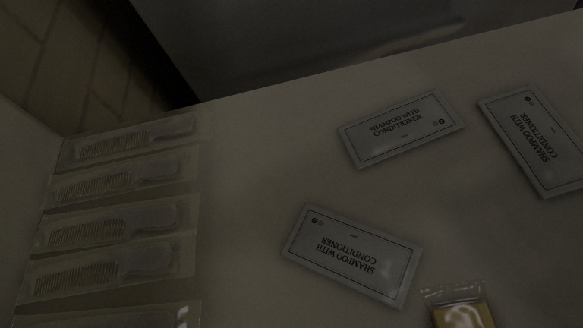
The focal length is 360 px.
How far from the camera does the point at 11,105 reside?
1.134 feet

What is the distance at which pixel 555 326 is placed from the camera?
21.4 cm

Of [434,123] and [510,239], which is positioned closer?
[510,239]

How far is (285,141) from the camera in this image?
12.89 inches

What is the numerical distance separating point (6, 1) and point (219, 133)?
281 mm

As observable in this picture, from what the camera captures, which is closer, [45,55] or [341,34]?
[45,55]

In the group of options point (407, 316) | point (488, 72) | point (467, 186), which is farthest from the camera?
point (488, 72)

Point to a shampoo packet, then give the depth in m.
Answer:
(520,108), 0.282 m

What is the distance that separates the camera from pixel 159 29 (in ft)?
1.722

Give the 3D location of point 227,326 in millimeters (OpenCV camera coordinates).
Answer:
(-46, 118, 259)

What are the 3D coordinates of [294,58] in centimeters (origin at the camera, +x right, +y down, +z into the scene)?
(0.4, -17.6, 59.7)

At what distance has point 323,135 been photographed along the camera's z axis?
32.1 cm

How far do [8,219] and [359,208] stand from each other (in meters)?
0.309

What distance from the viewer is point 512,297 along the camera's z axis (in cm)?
22.6

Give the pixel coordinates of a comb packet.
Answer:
(173,217)

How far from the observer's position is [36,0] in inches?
16.86

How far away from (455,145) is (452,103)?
4.2 cm

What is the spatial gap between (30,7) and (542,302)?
568 millimetres

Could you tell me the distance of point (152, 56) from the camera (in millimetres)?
690
